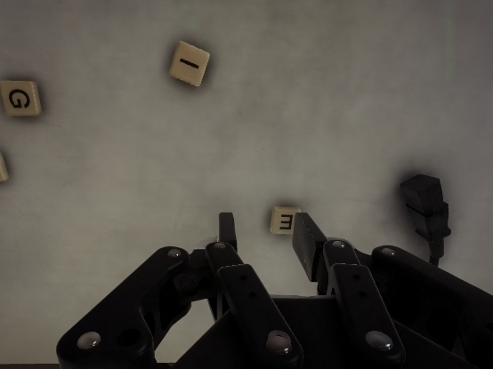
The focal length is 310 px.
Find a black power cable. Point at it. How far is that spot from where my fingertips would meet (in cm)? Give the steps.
Where the fingertips would meet: at (261, 228), depth ≈ 17.5 cm
Black power cable: at (430, 189), depth ≈ 19.0 cm
Forward = object depth - fingertip depth = 19.0 - 17.5 = 1.5 cm
Right of the fingertips ≈ 10.7 cm
Down from the fingertips ≈ -2.3 cm
Straight-line distance = √(forward² + right² + down²) = √(1.5² + 10.7² + (-2.3)²) = 11.0 cm
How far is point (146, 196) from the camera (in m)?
0.210
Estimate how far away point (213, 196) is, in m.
0.212
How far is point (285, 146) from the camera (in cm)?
20.2
